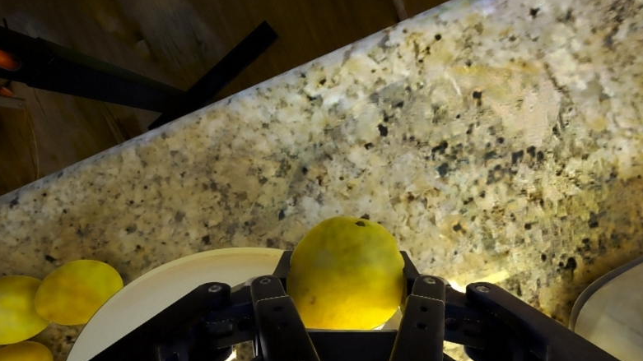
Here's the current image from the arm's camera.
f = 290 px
The remaining forward travel before the fingers are even with the yellow lemon at (0, 308) is 8.6 cm.
With respect to the gripper tips, the lateral displacement of the yellow lemon at (0, 308) is 30.8 cm left.
For the fingers to point right at the yellow lemon at (0, 308), the wrist-cam view says move down.
